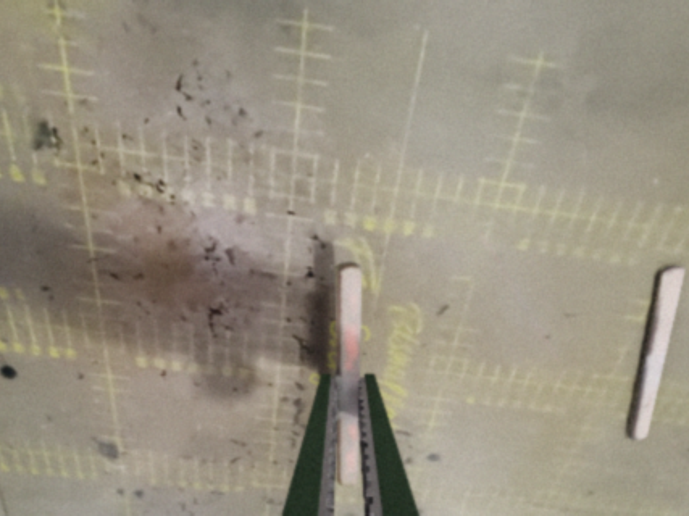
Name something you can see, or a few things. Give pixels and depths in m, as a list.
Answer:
- wooden stick (350, 331): 0.112 m
- white wooden slat (641, 405): 0.163 m

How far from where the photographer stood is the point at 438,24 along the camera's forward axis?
0.360 ft

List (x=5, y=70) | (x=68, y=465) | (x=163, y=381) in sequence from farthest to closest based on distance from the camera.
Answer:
(x=68, y=465) → (x=163, y=381) → (x=5, y=70)

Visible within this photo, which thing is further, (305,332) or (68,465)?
(68,465)

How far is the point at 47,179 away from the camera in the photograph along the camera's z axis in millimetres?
128

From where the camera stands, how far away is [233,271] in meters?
0.142

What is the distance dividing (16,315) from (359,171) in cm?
21.3

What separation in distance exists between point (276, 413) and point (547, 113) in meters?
0.226

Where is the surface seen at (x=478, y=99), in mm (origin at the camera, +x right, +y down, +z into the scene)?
(62, -73, 118)

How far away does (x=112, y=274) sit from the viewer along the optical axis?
14.2 centimetres

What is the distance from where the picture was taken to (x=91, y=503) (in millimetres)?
194

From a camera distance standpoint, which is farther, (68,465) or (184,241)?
(68,465)

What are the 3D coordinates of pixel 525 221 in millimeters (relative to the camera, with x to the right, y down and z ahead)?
(94, -19, 133)

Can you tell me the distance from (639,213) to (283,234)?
0.186 m

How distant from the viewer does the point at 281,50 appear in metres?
0.113

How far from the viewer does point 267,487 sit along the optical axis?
189 mm

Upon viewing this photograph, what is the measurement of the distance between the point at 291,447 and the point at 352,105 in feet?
0.705

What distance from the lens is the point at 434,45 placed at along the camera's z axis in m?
0.112
